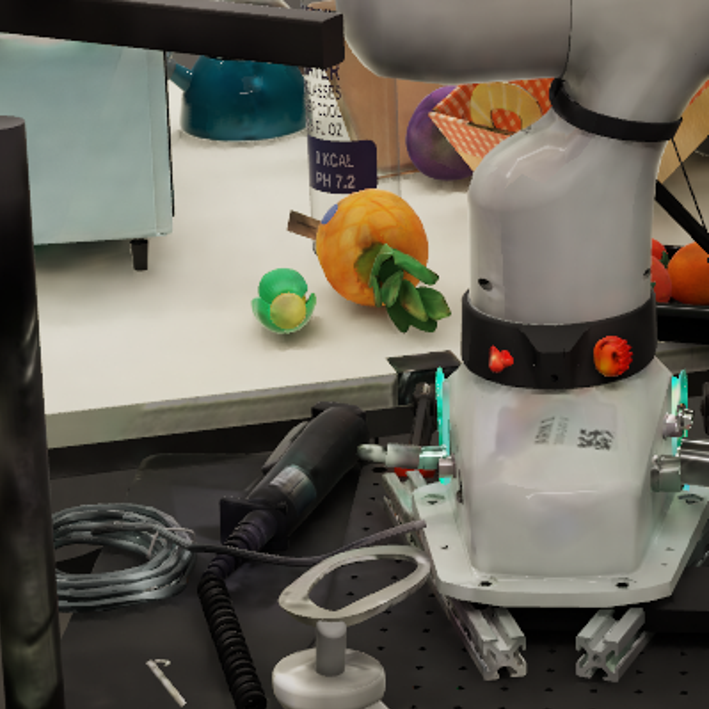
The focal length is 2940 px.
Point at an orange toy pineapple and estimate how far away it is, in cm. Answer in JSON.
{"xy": [359, 237], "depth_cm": 219.7}
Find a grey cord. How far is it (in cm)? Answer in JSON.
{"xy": [240, 555], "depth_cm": 184.9}
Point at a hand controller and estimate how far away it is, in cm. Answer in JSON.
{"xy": [331, 690], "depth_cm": 160.4}
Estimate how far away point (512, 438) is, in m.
1.740
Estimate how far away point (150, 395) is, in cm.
209.2
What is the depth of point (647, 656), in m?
1.721
